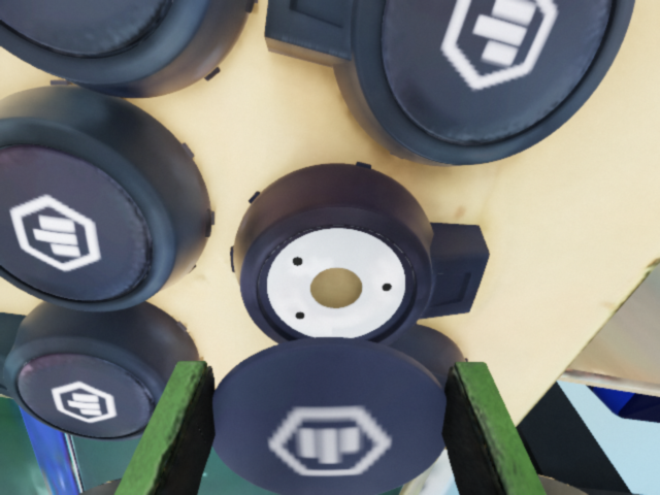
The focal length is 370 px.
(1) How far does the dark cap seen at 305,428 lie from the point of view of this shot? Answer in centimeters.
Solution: 9.0
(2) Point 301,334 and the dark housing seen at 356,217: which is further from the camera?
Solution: point 301,334
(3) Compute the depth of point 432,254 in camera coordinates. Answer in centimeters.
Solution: 15.3
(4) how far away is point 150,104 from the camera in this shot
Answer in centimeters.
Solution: 14.1
